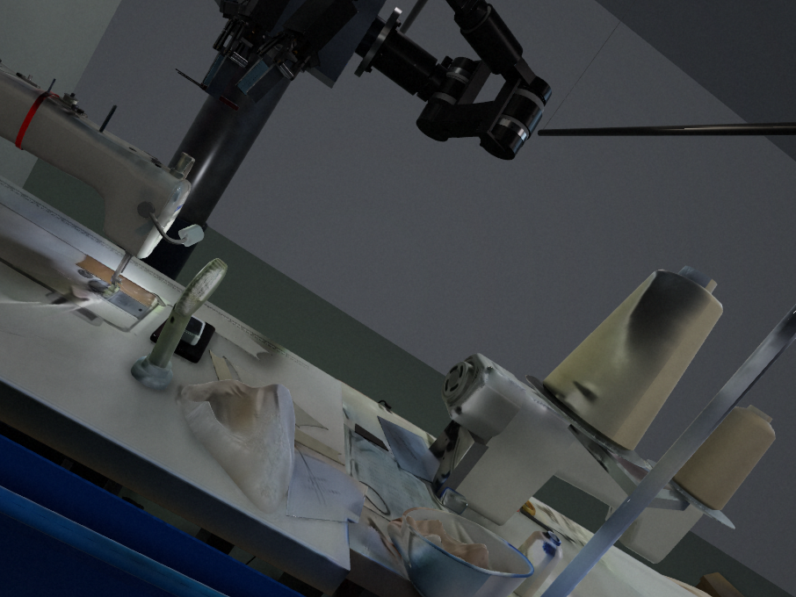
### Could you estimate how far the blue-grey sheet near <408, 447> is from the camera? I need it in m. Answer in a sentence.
The blue-grey sheet near <408, 447> is at a depth of 1.116 metres.

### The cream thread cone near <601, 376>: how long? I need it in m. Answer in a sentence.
The longest visible dimension of the cream thread cone near <601, 376> is 0.234 metres.

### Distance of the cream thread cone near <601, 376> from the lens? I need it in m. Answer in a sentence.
The cream thread cone near <601, 376> appears at a camera distance of 0.679 metres.

